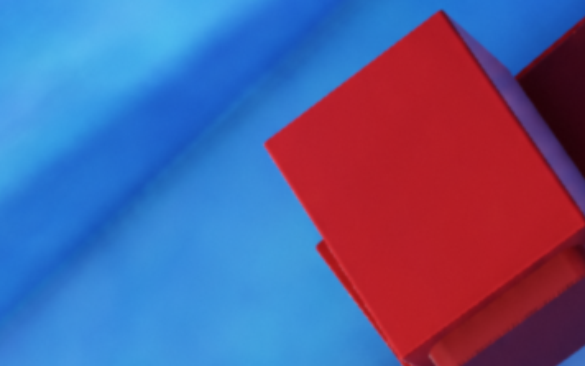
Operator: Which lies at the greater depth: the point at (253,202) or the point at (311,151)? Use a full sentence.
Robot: Between the point at (253,202) and the point at (311,151), the object deeper in the scene is the point at (253,202).
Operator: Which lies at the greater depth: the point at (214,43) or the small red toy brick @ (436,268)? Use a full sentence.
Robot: Between the point at (214,43) and the small red toy brick @ (436,268), the object deeper in the scene is the point at (214,43).
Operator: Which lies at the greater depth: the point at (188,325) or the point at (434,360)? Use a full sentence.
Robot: Between the point at (188,325) and the point at (434,360), the object deeper in the scene is the point at (188,325).
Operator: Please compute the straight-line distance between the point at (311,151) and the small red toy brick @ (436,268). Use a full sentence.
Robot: The real-world distance between the point at (311,151) and the small red toy brick @ (436,268) is approximately 26 millimetres.
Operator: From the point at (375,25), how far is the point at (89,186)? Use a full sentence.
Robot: The Euclidean distance from the point at (375,25) to the point at (89,186) measures 54 millimetres.
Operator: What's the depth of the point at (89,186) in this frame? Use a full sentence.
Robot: The distance from the camera to the point at (89,186) is 431 millimetres.
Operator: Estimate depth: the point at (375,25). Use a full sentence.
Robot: The distance between the lens and the point at (375,25) is 435 millimetres.
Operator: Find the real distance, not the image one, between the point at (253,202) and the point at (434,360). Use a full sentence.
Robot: Between the point at (253,202) and the point at (434,360), the distance is 80 millimetres.
